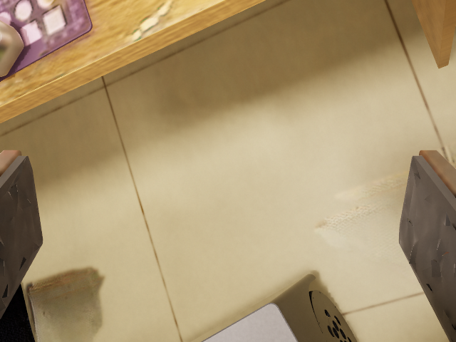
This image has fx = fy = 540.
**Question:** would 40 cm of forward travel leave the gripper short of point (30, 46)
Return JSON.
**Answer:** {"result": false}

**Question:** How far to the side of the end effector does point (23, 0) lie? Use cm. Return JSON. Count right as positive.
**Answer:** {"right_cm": -13.3}

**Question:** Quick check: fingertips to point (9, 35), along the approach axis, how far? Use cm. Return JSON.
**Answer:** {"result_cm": 22.6}

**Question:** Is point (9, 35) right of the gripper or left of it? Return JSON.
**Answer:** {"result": "left"}

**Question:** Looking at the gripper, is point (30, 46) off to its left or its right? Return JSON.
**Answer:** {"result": "left"}

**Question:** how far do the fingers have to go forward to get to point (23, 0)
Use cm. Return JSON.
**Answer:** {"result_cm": 25.7}

